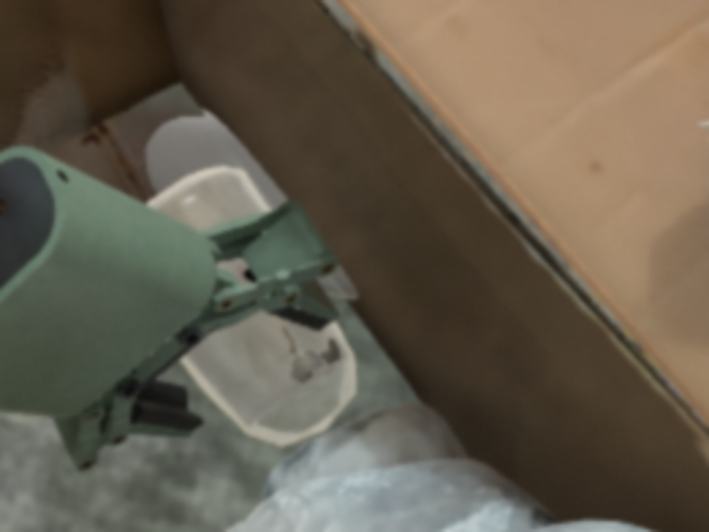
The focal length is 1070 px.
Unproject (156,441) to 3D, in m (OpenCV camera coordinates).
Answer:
(-0.102, 0.090, 0.542)

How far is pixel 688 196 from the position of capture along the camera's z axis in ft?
1.158

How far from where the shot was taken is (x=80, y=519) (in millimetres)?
525

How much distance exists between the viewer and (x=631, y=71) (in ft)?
1.215

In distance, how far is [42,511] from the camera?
0.523 metres

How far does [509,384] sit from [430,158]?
109mm

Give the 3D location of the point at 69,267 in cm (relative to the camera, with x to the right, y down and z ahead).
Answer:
(-8.7, 0.0, 32.0)

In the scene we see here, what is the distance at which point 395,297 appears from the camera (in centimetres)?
48.8

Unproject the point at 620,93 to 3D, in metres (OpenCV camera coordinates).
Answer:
(0.084, -0.055, 0.366)

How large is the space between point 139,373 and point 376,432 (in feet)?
0.364

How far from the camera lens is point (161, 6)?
529mm

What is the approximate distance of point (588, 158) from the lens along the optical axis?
35.2cm

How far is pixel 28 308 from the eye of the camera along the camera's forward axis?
326 mm

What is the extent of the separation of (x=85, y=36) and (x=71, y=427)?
19.1cm

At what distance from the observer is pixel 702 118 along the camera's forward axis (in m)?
0.367
